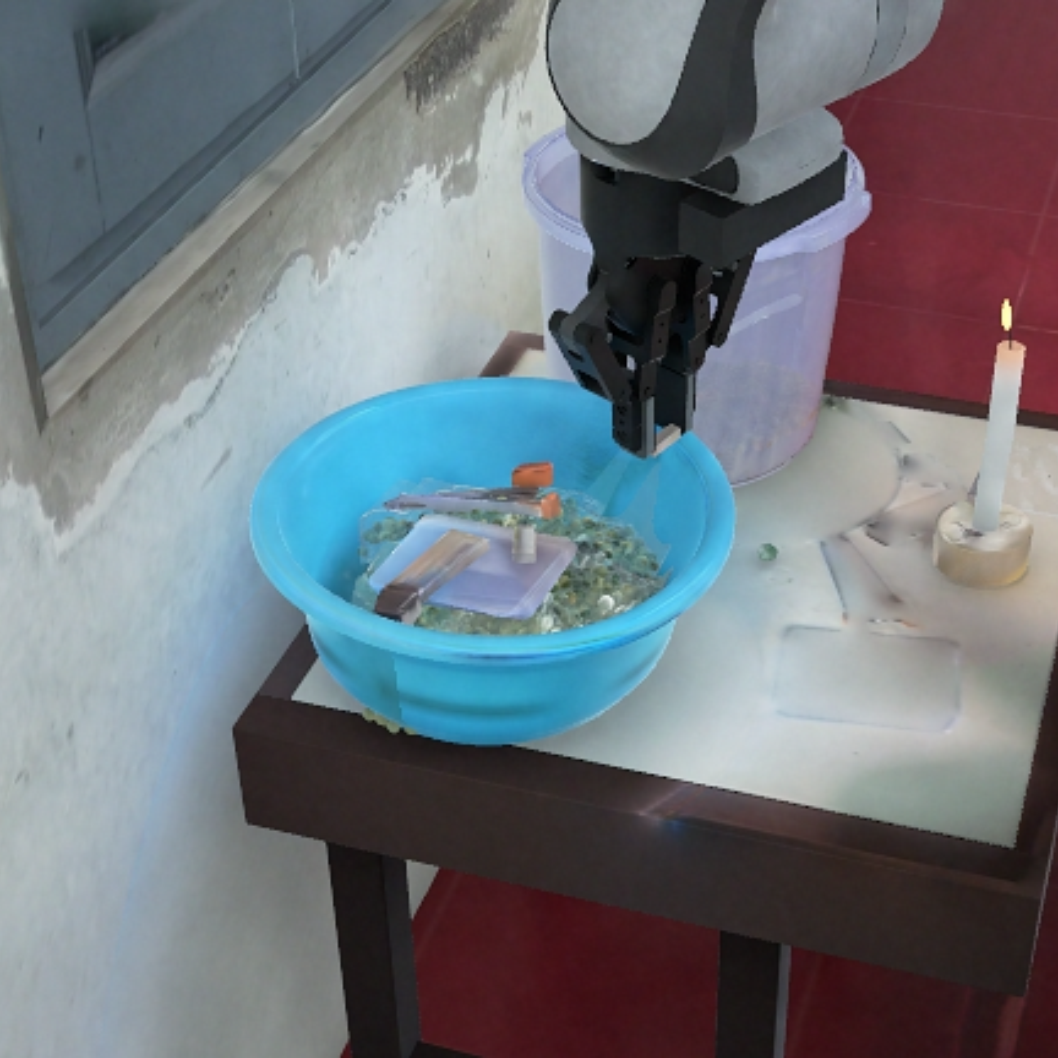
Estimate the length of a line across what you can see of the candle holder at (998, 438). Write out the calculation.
Actual span ≈ 14.2 cm
Edge pixels: (974, 585), (1015, 340)
Apparent span = √((1015 - 974)² + (585 - 340)²) = 248 px
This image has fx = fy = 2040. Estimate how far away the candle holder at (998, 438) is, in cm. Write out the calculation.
Distance from the camera = focal length · actual span / apparent span = 2040 · 14.2 / 248 = 116.8 cm
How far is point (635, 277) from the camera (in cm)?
97.8
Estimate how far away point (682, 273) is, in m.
1.004
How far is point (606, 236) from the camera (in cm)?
96.4
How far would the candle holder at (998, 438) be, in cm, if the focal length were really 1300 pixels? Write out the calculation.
Distance from the camera = focal length · actual span / apparent span = 1300 · 14.2 / 248 = 74.4 cm
